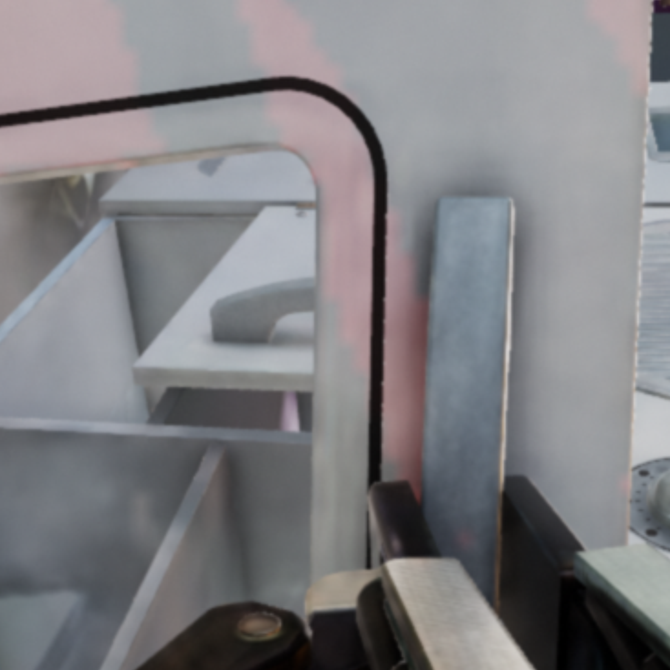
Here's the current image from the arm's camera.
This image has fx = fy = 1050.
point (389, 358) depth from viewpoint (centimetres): 19.0
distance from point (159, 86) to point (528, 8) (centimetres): 6.7
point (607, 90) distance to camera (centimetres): 18.1
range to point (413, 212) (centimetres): 18.8
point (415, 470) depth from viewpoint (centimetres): 18.9
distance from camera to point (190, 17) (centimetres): 19.4
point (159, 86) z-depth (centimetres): 19.6
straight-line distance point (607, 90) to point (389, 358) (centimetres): 5.8
